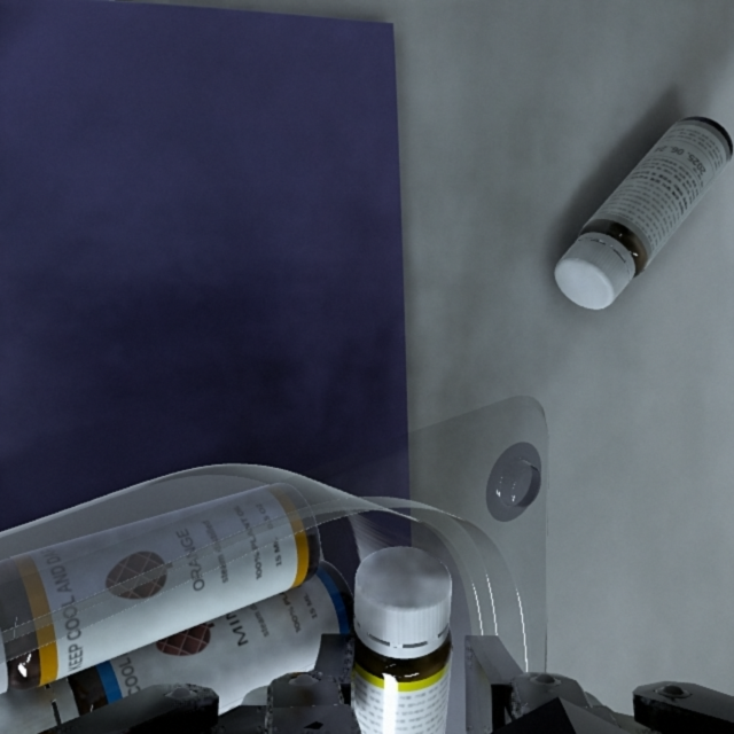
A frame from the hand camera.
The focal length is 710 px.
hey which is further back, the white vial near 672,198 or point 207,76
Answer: white vial near 672,198
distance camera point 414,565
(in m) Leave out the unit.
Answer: 0.156
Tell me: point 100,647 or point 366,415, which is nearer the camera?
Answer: point 100,647
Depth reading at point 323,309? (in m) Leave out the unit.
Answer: 0.176
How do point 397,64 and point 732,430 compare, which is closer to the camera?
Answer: point 397,64
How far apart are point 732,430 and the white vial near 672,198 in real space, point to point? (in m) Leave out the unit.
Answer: 0.166
